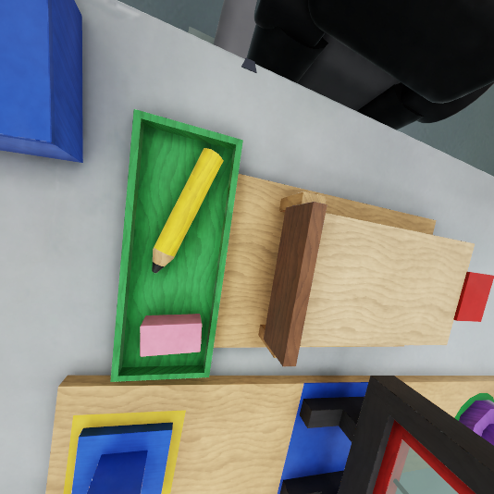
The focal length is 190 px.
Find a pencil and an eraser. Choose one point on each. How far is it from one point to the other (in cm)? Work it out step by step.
Pencil: at (164, 247), depth ≈ 11.3 cm
Eraser: at (154, 328), depth ≈ 11.6 cm
Offset in the image plane ≈ 4.9 cm
Depth offset = 11.6 - 11.3 = 0.3 cm
Distance = √(offset in the image plane² + depth offset²) = √(4.9² + 0.3²) = 4.9 cm
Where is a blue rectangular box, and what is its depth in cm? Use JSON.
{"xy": [66, 60], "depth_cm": 9.4}
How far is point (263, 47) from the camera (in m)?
0.296
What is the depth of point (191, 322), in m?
0.123
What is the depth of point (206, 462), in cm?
15.2
